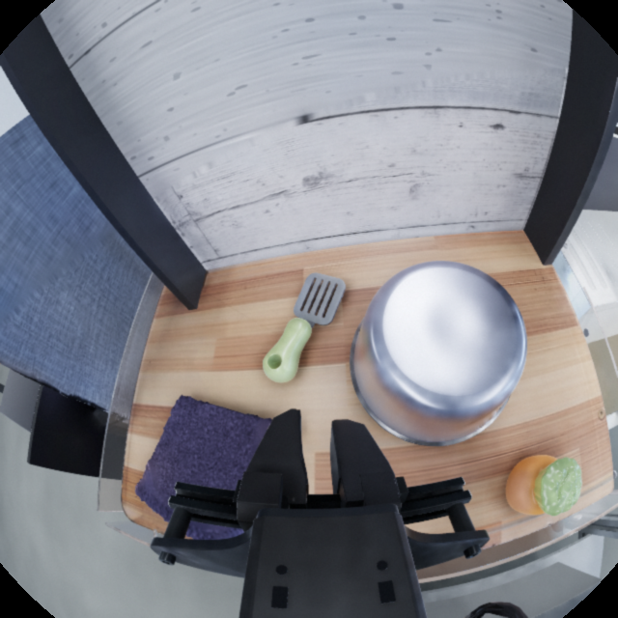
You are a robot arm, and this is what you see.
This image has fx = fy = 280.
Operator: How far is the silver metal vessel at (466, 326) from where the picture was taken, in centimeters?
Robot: The silver metal vessel at (466, 326) sits about 12.9 cm away.
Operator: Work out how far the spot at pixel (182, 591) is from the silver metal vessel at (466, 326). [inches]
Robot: 38.9 in
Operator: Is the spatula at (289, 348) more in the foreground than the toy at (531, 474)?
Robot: Nope
